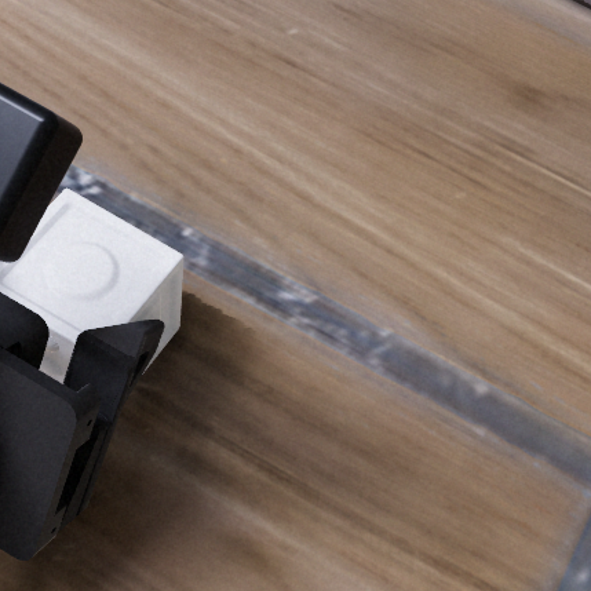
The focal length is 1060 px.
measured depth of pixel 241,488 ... 0.406 m.
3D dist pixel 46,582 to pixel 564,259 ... 0.267 m.
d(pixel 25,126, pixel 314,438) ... 0.193 m.
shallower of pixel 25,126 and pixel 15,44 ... Pixel 25,126.
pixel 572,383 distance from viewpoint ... 0.450 m.
